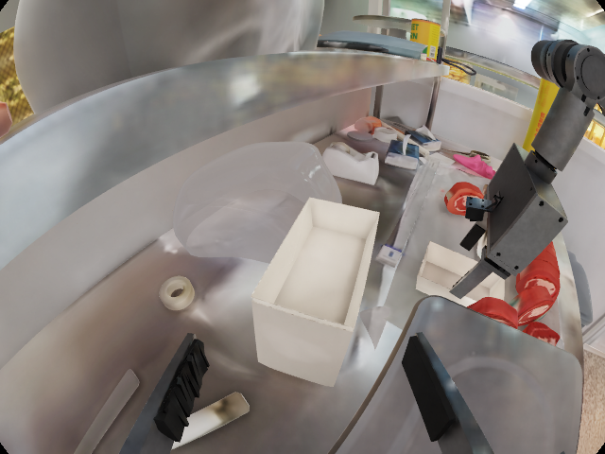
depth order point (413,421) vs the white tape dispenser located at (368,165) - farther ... The white tape dispenser located at (368,165)
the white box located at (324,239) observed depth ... 29.1cm
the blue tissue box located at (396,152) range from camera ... 64.0cm
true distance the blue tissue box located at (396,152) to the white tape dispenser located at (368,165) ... 14.9cm
